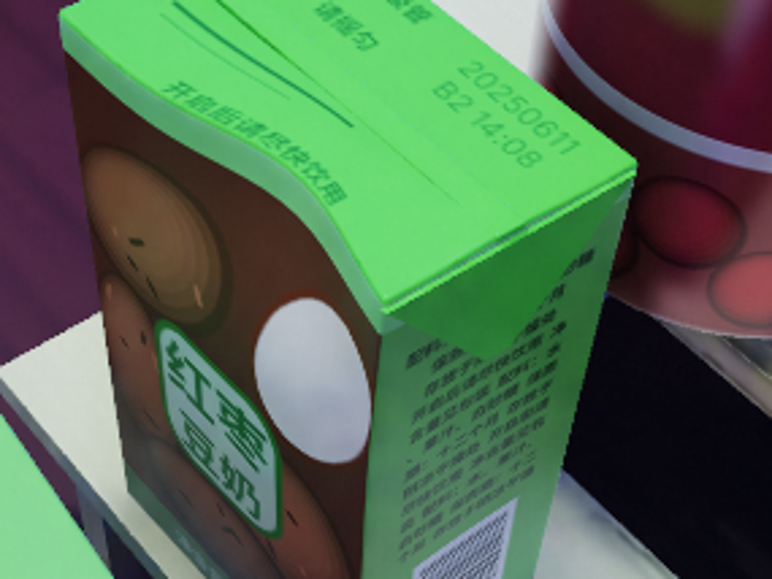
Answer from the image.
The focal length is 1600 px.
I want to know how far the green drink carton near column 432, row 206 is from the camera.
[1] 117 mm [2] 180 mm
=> [2]
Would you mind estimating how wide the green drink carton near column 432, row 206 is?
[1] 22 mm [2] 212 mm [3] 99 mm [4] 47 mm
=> [3]
